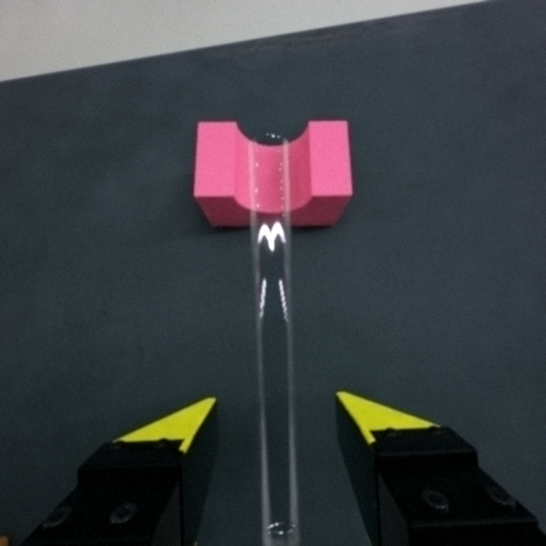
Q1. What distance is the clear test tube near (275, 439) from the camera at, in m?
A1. Somewhere near 0.120 meters.

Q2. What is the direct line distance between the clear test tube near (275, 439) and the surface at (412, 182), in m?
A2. roughly 0.170 meters

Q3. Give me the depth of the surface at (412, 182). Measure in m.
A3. 0.172 meters, roughly.

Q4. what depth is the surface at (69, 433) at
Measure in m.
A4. Somewhere near 0.142 meters.

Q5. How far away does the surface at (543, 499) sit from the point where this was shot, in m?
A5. 0.135 meters or so.

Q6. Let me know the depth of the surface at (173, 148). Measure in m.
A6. I'd say 0.179 meters.

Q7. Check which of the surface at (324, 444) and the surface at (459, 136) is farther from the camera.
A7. The farther one is the surface at (459, 136).

